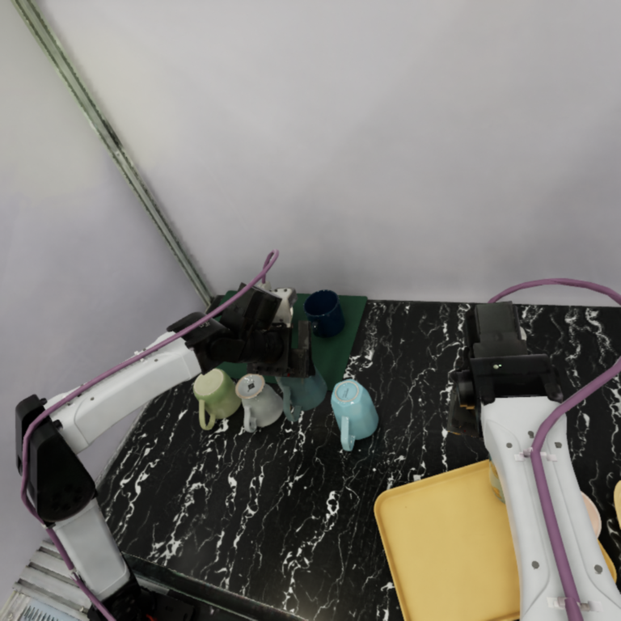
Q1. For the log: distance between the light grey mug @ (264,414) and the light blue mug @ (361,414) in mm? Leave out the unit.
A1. 229

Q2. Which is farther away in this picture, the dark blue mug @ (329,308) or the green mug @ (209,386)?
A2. dark blue mug

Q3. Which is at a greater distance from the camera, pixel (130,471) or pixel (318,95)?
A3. pixel (130,471)

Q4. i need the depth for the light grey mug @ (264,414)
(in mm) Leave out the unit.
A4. 927

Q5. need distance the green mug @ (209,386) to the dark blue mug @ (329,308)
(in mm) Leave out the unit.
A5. 359

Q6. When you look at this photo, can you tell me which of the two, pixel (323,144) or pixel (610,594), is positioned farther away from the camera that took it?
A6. pixel (323,144)

